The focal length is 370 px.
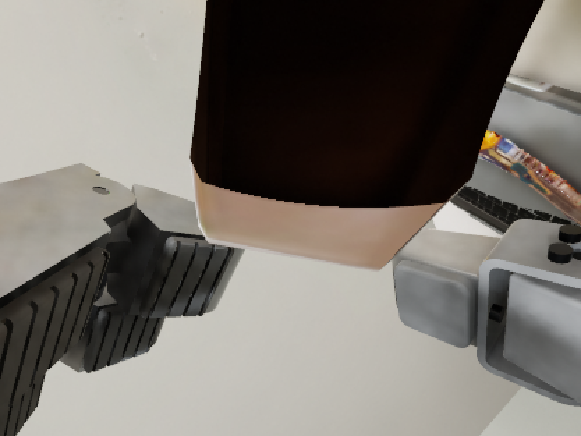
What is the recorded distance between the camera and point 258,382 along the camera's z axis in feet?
1.80

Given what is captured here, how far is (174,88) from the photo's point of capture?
1.217ft

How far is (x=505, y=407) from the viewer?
103.9cm

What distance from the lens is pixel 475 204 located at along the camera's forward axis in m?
0.45

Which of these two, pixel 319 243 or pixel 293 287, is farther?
pixel 293 287

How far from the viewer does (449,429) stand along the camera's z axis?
0.91 meters

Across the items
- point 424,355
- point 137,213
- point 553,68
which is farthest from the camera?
point 424,355

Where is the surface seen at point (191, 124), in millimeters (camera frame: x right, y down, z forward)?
(-100, -94, 388)

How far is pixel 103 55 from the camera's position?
337 mm

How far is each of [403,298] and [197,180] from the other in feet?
0.26

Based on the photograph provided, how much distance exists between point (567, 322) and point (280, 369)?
0.55 m

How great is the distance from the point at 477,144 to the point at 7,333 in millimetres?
54

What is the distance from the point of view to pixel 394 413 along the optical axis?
0.76 m

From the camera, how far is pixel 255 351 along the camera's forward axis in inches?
20.71

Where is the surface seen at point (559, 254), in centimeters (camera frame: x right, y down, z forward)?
(4.7, 0.6, 6.2)

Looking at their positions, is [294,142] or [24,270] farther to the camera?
[24,270]

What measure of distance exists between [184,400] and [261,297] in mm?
171

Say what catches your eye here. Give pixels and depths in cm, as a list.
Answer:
- utility knife (560, 191): 31.2 cm
